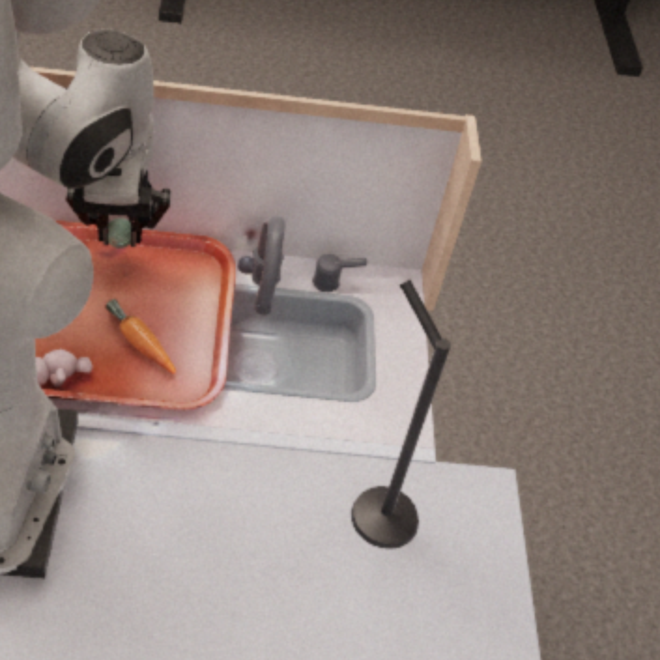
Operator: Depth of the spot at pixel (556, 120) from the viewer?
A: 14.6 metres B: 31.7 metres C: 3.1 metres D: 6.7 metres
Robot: C
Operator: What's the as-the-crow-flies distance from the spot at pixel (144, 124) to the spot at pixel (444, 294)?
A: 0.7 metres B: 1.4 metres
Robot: B
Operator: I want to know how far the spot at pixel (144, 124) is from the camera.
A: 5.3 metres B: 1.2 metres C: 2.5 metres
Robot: B
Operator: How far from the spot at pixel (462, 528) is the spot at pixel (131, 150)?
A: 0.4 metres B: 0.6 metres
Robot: B
